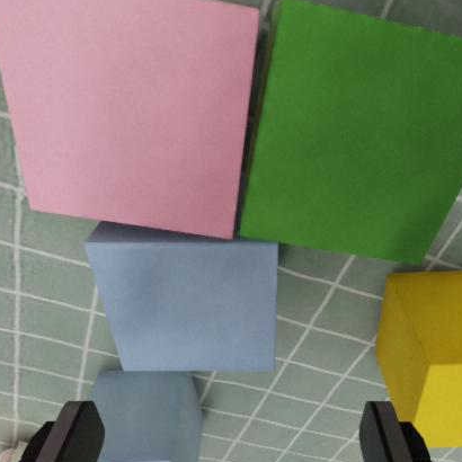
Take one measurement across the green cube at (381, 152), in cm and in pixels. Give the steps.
Physical size ≈ 7.2 cm
Endpoints: (364, 255), (403, 23)
Size in pixels = √((403 - 364)² + (255 - 23)²) = 235 px
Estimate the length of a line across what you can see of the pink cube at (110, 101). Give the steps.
Physical size ≈ 6.9 cm
Endpoints: (3, 88), (246, 118)
Size in pixels = √((246 - 3)² + (118 - 88)²) = 245 px
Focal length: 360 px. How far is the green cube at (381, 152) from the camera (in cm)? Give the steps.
Distance = focal length · physical size / size in pixels = 360 · 7.2 / 235 = 11.0 cm
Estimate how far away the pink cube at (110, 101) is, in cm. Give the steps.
Distance = focal length · physical size / size in pixels = 360 · 6.9 / 245 = 10.1 cm
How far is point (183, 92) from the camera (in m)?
0.102
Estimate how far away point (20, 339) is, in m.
0.259
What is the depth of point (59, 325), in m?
0.249
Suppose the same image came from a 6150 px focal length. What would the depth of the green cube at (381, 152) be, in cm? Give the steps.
Distance = focal length · physical size / size in pixels = 6150 · 7.2 / 235 = 188.4 cm
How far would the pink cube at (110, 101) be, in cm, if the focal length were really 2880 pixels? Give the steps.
Distance = focal length · physical size / size in pixels = 2880 · 6.9 / 245 = 81.1 cm
